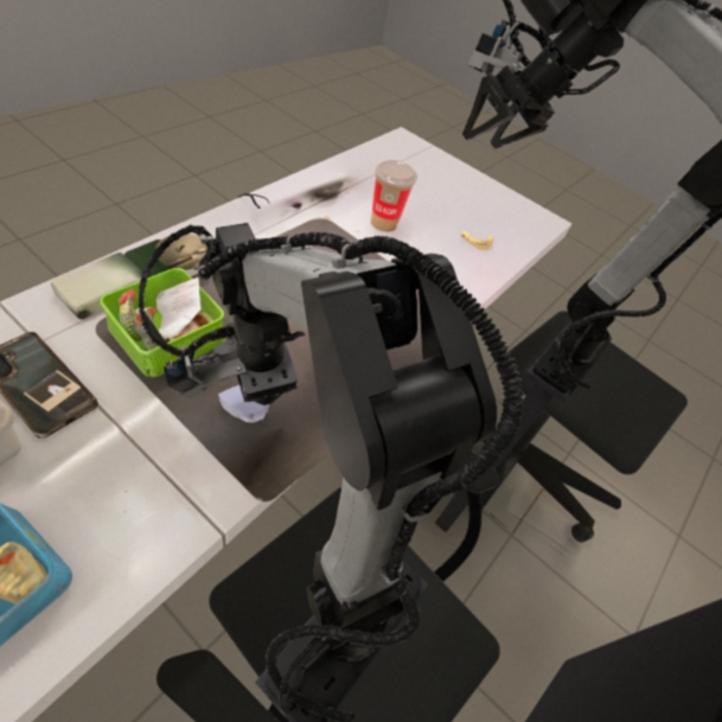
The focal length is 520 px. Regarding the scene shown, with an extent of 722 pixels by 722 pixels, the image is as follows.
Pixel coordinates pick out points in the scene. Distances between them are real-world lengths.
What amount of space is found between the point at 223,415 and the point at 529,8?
70.3 cm

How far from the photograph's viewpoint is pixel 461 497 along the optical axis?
136.5cm

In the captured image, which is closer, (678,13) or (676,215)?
(678,13)

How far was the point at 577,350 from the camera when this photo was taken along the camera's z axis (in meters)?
0.89

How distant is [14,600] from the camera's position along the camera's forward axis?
1.728ft

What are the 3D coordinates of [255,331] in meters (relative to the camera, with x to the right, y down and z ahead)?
(-0.111, -0.031, 0.543)

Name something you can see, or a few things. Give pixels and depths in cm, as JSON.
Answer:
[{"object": "white paper note", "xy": [174, 313], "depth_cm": 82.5}, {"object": "dark phone", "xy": [40, 388], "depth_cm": 71.1}]

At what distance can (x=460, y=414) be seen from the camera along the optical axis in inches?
11.90

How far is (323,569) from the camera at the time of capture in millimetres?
479

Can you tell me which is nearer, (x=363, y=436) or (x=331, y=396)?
(x=363, y=436)

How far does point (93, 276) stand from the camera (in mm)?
832

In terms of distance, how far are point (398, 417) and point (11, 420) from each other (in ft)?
1.78

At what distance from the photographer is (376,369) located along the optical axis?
284mm

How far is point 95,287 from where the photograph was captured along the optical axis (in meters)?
0.82

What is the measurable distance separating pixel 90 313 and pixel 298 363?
0.34 m

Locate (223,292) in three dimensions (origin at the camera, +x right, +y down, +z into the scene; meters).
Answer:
(-0.128, -0.064, 0.480)

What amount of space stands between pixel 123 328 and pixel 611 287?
0.73 m

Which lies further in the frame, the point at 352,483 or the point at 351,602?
the point at 351,602
